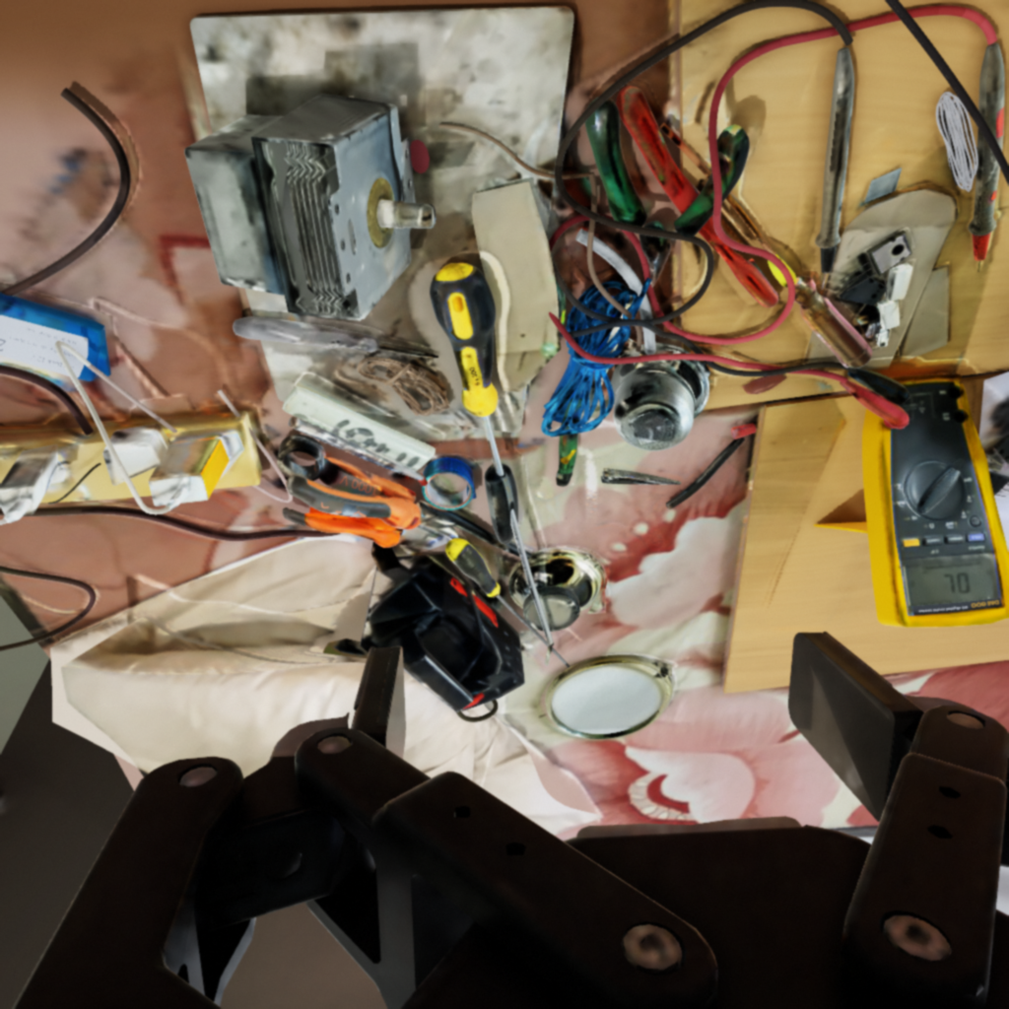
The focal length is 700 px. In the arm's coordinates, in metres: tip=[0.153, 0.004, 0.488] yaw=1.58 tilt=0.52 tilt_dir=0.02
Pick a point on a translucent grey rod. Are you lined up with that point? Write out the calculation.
Translucent grey rod: at (284, 330)
Going straight down, the gripper lands at: (503, 157)
Gap right in the picture ≈ -0.158 m
Gap up in the picture ≈ -0.116 m
Picture right, in the arm's axes = (cos(yaw), sin(yaw)) = (cos(1.58), sin(1.58)) = (-0.009, 1.000)
Picture up, in the arm's axes = (-sin(yaw), cos(yaw)) = (-1.000, -0.009)
Move = gap right × picture right + gap up × picture up = -0.158 × (-0.009, 1.000) + (-0.116) × (-1.000, -0.009) = (0.117, -0.157) m
Target = tip + move = (0.153, 0.004) + (0.117, -0.157) = (0.270, -0.153) m
Length of the move = √(0.117² + (-0.157)²) = 0.196 m
Lined up (within 0.02 m)? 0.196 ≥ 0.02, so no
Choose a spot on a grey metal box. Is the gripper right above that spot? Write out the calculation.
Grey metal box: at (272, 202)
Going straight down, the gripper lands at: (503, 157)
Gap right in the picture ≈ -0.134 m
Gap up in the picture ≈ -0.004 m
Picture right, in the arm's axes = (cos(yaw), sin(yaw)) = (cos(1.58), sin(1.58)) = (-0.009, 1.000)
Picture up, in the arm's axes = (-sin(yaw), cos(yaw)) = (-1.000, -0.009)
Move = gap right × picture right + gap up × picture up = -0.134 × (-0.009, 1.000) + (-0.004) × (-1.000, -0.009) = (0.005, -0.134) m
Target = tip + move = (0.153, 0.004) + (0.005, -0.134) = (0.158, -0.130) m
Length of the move = √(0.005² + (-0.134)²) = 0.134 m
Lined up (within 0.02 m)? 0.134 ≥ 0.02, so no
